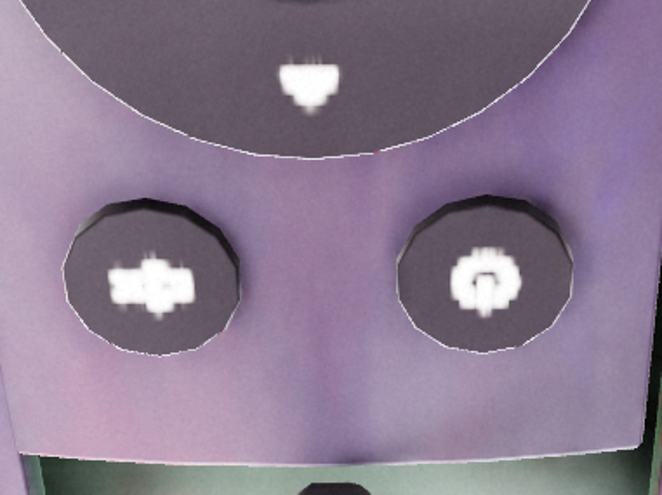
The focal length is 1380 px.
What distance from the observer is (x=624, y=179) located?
8.2 cm

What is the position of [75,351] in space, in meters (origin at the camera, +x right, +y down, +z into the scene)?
(-0.016, 0.007, 0.089)

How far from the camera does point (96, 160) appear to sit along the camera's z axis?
82mm

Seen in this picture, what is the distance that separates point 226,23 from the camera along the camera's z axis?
0.075 meters

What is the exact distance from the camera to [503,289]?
0.274 ft

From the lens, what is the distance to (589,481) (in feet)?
0.373

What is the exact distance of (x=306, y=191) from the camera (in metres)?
0.081

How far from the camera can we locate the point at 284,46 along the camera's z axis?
0.076 metres

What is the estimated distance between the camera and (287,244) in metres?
0.083

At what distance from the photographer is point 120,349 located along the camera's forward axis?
0.089 metres

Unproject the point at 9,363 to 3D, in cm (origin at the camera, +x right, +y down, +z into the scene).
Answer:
(-2.1, 0.8, 9.1)

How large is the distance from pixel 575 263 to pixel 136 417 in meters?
0.030

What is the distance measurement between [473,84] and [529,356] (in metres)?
0.020

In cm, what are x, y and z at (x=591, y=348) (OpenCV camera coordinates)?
(1.7, 0.6, 8.8)
